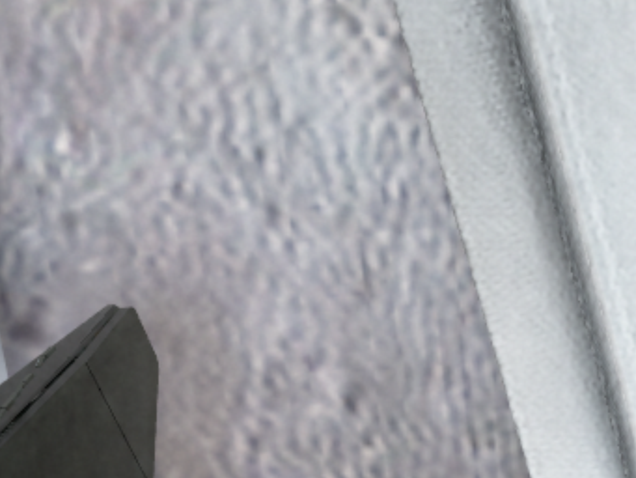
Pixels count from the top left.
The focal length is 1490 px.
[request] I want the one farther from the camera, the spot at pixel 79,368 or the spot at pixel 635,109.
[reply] spot at pixel 635,109
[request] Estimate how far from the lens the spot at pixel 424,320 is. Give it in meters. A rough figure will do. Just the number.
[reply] 0.30
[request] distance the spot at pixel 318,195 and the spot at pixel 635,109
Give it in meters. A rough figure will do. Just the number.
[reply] 0.06
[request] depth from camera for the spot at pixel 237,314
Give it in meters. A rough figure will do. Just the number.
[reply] 0.30
